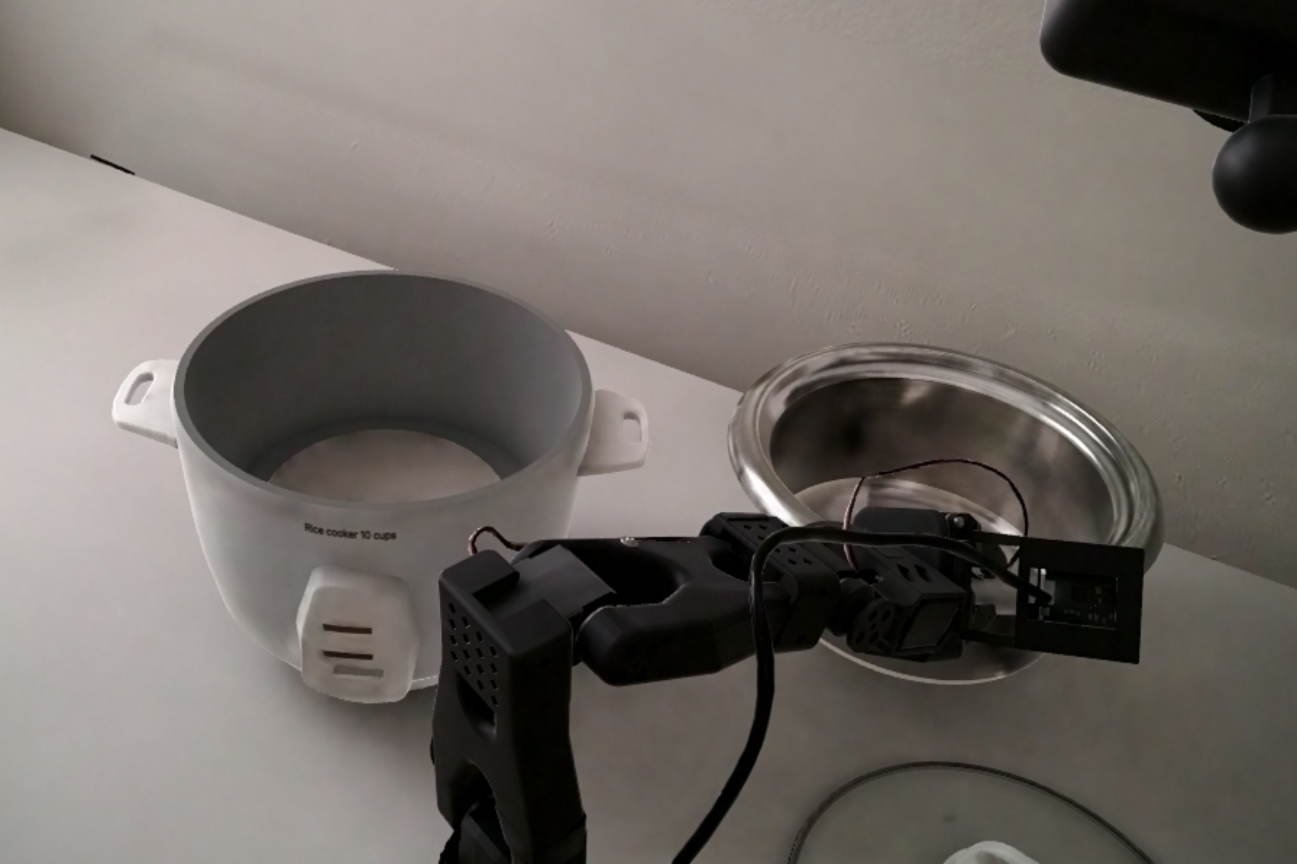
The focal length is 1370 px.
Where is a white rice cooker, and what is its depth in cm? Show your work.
Location: (416, 417)
Edges: (220, 594), (507, 292)
Apparent span = sqrt((507 - 220)**2 + (594 - 292)**2) = 417 px
Real span ~ 23.3 cm
Distance = focal length * real span / apparent span = 1370 * 23.3 / 417 = 76.5 cm
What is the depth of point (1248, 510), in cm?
88.8
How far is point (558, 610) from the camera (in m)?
0.457
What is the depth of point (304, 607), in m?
0.663
